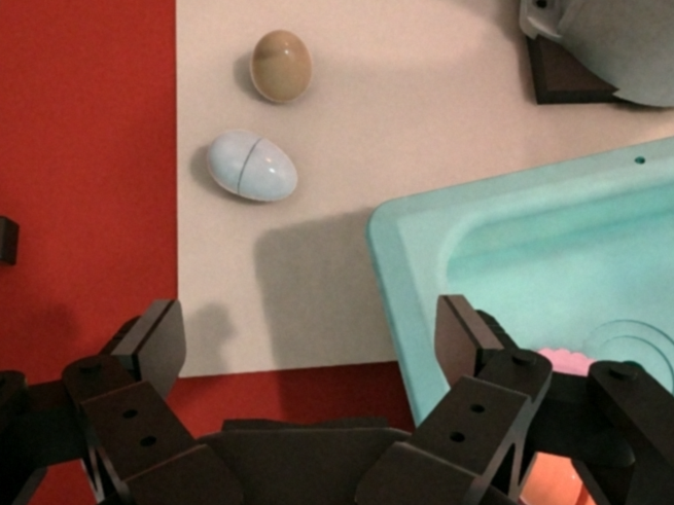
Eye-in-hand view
[request] what depth is the brown egg near [291, 72] at
Roughly is fine.
[reply] It's 0.32 m away.
[request] Find the distance between the spot at pixel [199, 404] and the camera. Roughly is fine.
[reply] About 0.29 m.
[request] Estimate depth: the spot at pixel [42, 105]. Roughly is fine.
[reply] It's about 0.34 m away.
[request] How far away does the white toy egg near [261, 164] sit from the point where this was shot? Roughly is fine.
[reply] 0.29 m from the camera.
[request] Distance of the spot at pixel [179, 399] from the lens? Roughly is fine.
[reply] It's 0.29 m away.
[request] camera to the spot at pixel [276, 501] distance pls
Roughly is fine.
[reply] Roughly 0.07 m.
